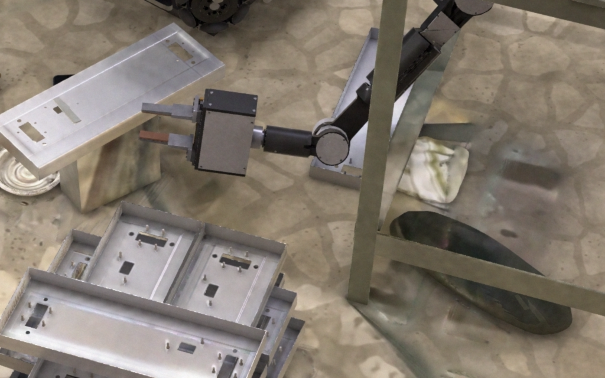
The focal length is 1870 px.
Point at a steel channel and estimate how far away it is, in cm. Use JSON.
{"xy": [112, 349], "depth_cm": 273.5}
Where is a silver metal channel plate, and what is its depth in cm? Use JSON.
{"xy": [121, 95], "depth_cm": 300.8}
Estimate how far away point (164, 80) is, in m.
3.038
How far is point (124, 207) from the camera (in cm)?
295.0
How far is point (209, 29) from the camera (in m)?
3.407
